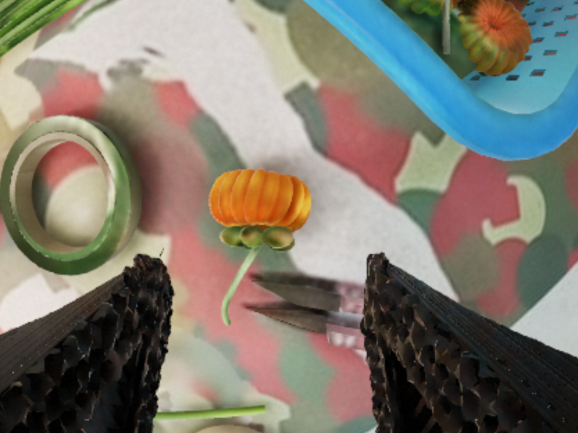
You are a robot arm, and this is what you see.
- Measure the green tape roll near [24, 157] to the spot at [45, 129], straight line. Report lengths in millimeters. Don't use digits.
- Fifteen millimetres
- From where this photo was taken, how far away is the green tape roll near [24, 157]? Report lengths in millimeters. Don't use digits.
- One hundred twenty millimetres
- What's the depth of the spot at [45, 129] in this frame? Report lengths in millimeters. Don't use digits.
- One hundred nineteen millimetres
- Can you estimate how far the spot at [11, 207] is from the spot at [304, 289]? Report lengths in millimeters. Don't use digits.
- One hundred twenty-three millimetres
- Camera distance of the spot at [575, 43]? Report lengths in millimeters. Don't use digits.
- Eighty-six millimetres
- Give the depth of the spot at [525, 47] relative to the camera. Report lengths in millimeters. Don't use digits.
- One hundred five millimetres
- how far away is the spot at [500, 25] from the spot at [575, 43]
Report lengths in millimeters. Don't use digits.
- Thirty millimetres
